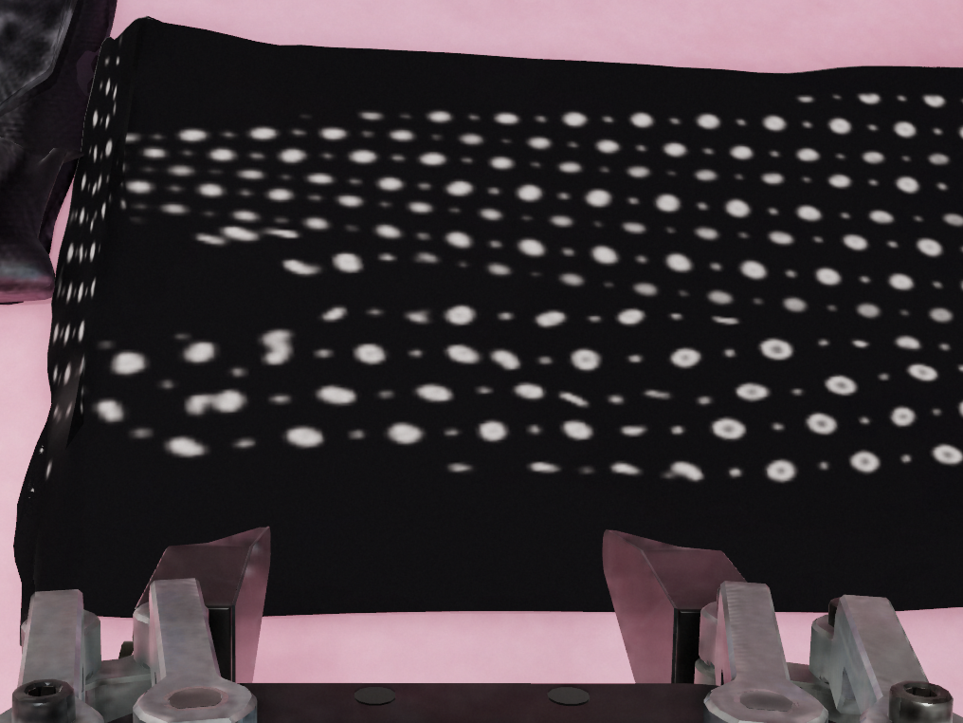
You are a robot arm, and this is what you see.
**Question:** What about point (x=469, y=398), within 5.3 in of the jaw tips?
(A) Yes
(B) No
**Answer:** B

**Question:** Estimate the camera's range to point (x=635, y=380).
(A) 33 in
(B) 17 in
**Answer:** B

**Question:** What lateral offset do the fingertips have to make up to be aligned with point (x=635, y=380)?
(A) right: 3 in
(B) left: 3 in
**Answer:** A

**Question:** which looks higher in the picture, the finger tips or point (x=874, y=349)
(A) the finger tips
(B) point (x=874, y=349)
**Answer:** B

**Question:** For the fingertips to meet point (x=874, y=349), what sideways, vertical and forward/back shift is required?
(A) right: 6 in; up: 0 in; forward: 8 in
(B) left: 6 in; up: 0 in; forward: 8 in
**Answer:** A

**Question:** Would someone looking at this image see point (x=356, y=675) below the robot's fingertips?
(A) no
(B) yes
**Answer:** B

